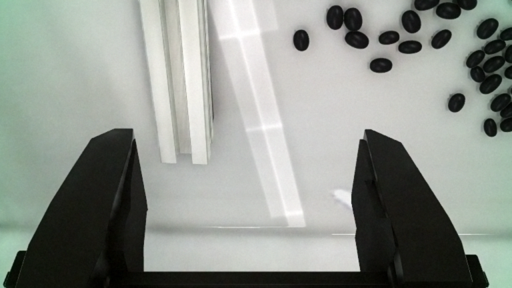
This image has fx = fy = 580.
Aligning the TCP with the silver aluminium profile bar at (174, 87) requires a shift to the left.
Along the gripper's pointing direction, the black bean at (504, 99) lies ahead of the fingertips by 3.1 inches.
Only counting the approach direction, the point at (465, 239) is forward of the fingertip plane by 3.2 inches.
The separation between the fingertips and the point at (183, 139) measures 3.5 inches.
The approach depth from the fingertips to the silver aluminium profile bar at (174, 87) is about 2.7 inches.
